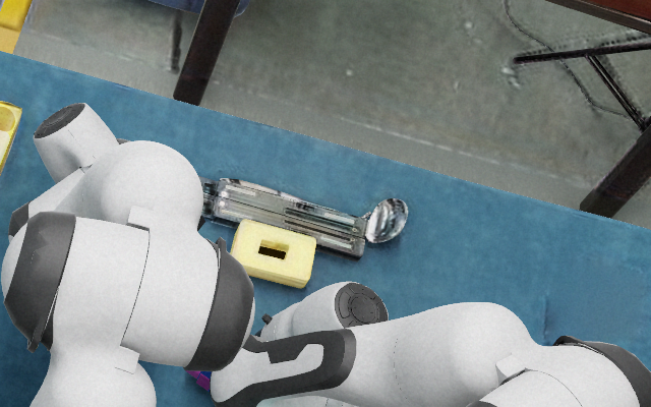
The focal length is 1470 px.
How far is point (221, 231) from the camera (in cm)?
204.2
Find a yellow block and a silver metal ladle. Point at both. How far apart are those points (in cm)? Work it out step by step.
Yellow block: pixel (285, 264), depth ≈ 201.0 cm
Silver metal ladle: pixel (388, 218), depth ≈ 211.9 cm
Difference in the image plane ≈ 15.8 cm
Depth difference = 211.9 - 201.0 = 10.9 cm
Distance = √(difference in the image plane² + depth difference²) = √(15.8² + 10.9²) = 19.2 cm
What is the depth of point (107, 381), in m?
1.22
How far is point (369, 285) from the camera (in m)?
2.07
